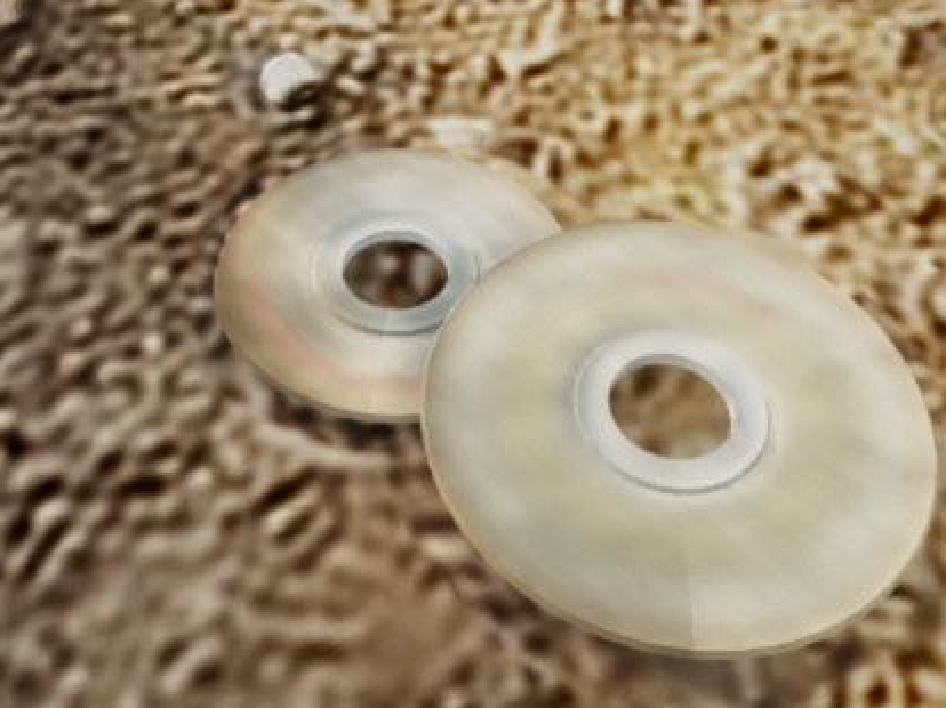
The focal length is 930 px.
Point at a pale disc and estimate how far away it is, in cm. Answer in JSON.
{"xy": [782, 517], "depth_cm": 11.1}
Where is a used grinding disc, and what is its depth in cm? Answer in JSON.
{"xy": [348, 350], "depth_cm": 13.2}
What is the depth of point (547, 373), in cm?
12.4
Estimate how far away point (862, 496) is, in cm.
11.2
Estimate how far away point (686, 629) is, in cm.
10.4
